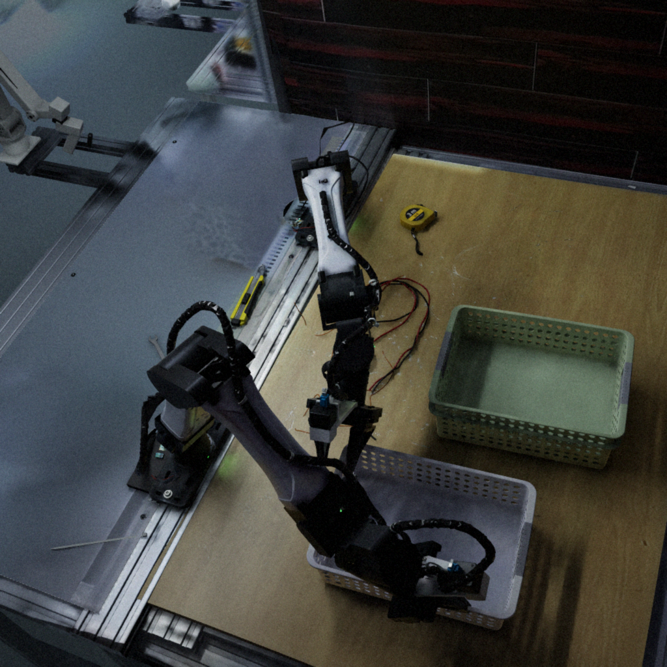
Operator: Which of the point at (x=68, y=338) and the point at (x=342, y=357) is the camera farther from?
Robot: The point at (x=68, y=338).
Operator: What distance is there between the green basket at (x=540, y=376) and the point at (x=448, y=314)?
Robot: 0.2 m.
Operator: Depth estimate for the green basket at (x=540, y=376), please.
Robot: 1.3 m.
Operator: What's the depth of the point at (x=563, y=563) in this frame?
Robot: 1.2 m.
